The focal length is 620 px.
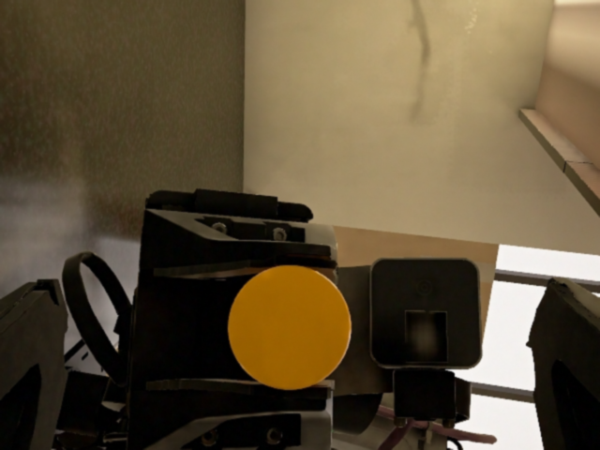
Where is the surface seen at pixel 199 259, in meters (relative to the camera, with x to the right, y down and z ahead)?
(-0.029, 0.010, 0.175)

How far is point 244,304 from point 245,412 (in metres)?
0.027

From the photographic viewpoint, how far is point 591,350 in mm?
85

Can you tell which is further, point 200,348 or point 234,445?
point 200,348

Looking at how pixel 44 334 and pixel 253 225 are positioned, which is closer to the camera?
pixel 44 334

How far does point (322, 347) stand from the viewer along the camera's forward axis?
141 mm

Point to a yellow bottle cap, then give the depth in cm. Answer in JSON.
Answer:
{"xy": [291, 319], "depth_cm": 14.3}

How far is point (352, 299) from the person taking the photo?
25.8 centimetres

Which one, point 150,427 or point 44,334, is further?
point 150,427

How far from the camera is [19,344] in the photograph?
9.0cm

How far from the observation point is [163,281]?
0.689 feet

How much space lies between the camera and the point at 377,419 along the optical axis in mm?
419

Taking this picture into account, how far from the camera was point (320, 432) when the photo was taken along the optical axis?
0.188 metres

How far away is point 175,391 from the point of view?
17.4cm

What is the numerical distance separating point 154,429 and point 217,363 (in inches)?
1.56

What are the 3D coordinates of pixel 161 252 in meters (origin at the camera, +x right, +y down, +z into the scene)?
(-0.043, 0.009, 0.193)

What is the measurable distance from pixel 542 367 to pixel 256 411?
0.070 metres

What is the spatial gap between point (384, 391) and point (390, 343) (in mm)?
32
